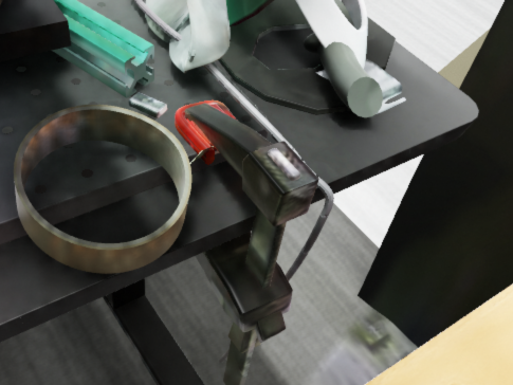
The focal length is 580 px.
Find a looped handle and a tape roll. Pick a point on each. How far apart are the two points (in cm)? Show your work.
Looped handle: pixel (324, 19), depth ≈ 38.2 cm
Tape roll: pixel (130, 253), depth ≈ 26.8 cm
Offset in the image plane ≈ 18.5 cm
Depth offset = 38.2 - 26.8 = 11.4 cm
Distance = √(offset in the image plane² + depth offset²) = √(18.5² + 11.4²) = 21.7 cm
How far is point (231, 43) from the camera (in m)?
0.410
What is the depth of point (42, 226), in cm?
25.8
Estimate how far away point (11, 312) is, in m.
0.262
